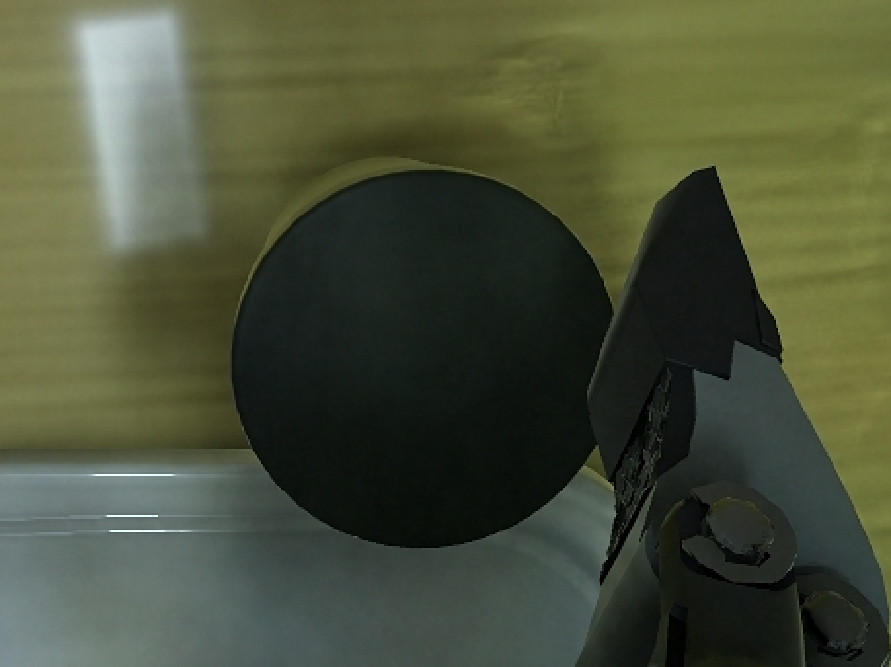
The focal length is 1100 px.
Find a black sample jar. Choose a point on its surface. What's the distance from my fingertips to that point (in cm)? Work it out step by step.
Where the fingertips would meet: pixel (287, 182), depth ≈ 13.3 cm
Black sample jar: pixel (463, 383), depth ≈ 17.6 cm
Forward = object depth - fingertip depth = 17.6 - 13.3 = 4.3 cm
Right of the fingertips ≈ 2.7 cm
Down from the fingertips ≈ 3.0 cm
Total distance = √(forward² + right² + down²) = √(4.3² + 2.7² + 3.0²) = 5.9 cm
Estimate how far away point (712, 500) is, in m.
0.086
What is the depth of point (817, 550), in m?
0.093
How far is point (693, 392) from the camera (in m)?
0.104
